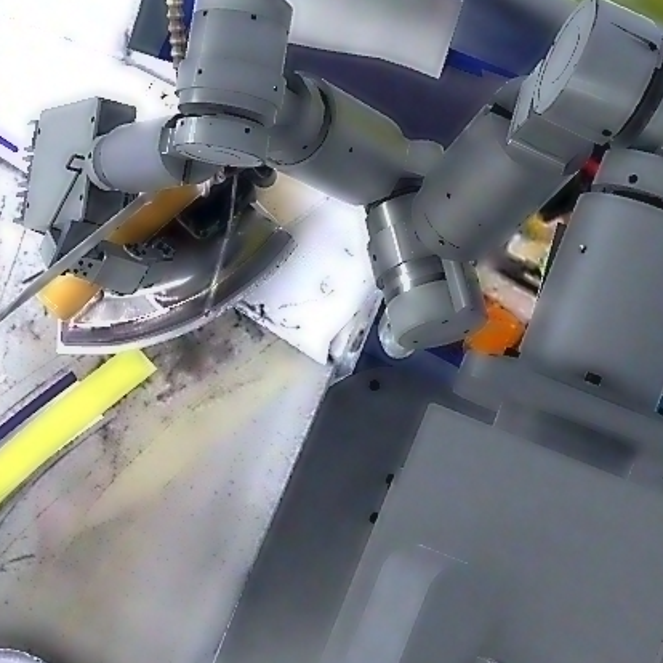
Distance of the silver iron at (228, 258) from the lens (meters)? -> 1.43 metres
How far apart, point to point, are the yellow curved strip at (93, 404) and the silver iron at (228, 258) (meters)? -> 0.19 metres
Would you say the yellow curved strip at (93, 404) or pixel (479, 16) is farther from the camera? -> pixel (479, 16)
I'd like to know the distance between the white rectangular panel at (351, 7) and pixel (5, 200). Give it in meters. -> 0.46 metres
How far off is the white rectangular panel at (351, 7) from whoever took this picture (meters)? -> 1.80 metres
